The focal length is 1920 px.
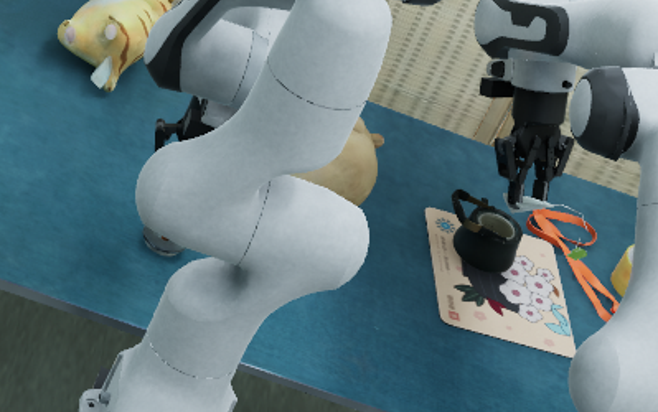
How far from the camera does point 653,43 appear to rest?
2.245m

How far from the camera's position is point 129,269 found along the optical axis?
2.484 m

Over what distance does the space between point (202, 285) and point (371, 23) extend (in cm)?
38.6

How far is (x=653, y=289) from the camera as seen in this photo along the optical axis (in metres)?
2.082

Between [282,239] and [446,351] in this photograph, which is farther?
[446,351]

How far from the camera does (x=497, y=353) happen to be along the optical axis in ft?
8.685

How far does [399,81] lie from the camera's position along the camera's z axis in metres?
3.384

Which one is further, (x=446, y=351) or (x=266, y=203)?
(x=446, y=351)

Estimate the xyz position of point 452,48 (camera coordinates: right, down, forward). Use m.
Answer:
(0.213, -0.272, 3.339)

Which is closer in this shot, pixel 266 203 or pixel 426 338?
pixel 266 203

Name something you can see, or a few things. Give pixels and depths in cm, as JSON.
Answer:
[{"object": "yellow plush toy", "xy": [112, 18], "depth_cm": 274.1}, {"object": "black kettle", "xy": [485, 252], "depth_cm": 276.2}, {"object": "orange lanyard", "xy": [545, 226], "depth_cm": 293.2}]

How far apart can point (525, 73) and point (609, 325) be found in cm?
66.8

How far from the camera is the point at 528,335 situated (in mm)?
2703

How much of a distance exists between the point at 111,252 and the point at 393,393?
1.342 ft

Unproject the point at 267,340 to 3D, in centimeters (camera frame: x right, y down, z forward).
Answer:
(-7.9, 17.4, 248.0)

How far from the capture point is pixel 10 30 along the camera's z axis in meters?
2.809

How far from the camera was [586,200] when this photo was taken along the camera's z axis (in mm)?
3053

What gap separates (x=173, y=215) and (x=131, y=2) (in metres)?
0.845
